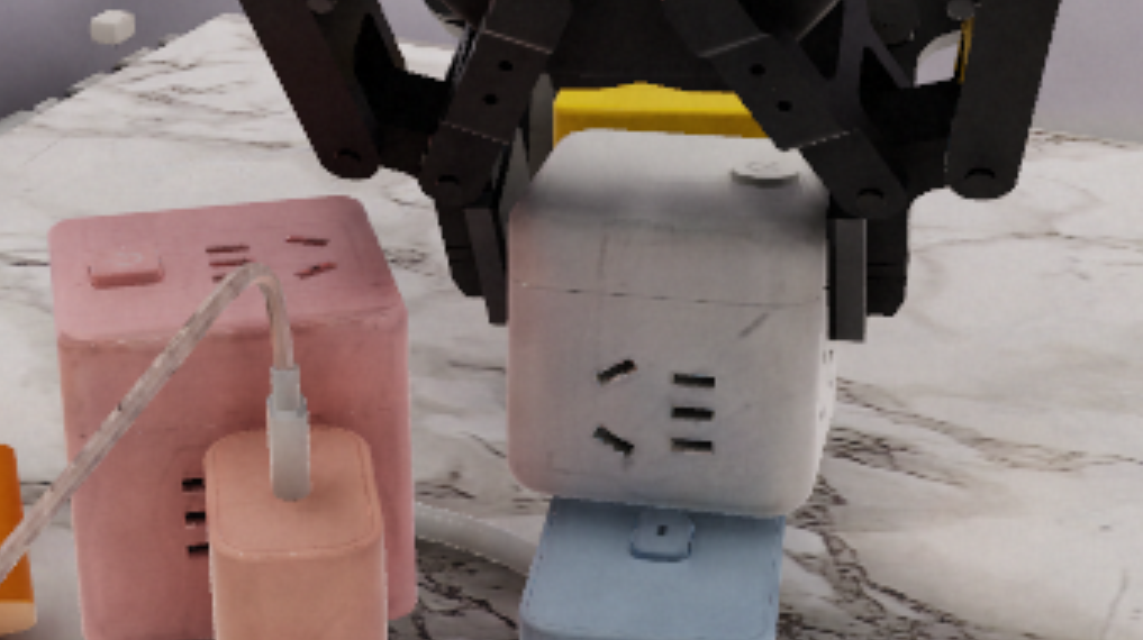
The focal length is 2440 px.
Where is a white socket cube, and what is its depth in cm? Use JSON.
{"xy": [672, 284], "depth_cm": 43.6}
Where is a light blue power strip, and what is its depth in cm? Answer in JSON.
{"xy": [659, 631], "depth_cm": 41.3}
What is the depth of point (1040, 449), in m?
0.545
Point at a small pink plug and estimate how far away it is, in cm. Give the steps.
Position in the image: (318, 628)
Edge pixels: (212, 576), (384, 565)
Size in pixels = √((384 - 212)² + (576 - 565)²) = 172 px
Actual size ≈ 2.7 cm
Depth = focal length · actual size / size in pixels = 2440 · 2.7 / 172 = 38.3 cm
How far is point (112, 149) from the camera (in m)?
0.741
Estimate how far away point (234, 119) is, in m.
0.761
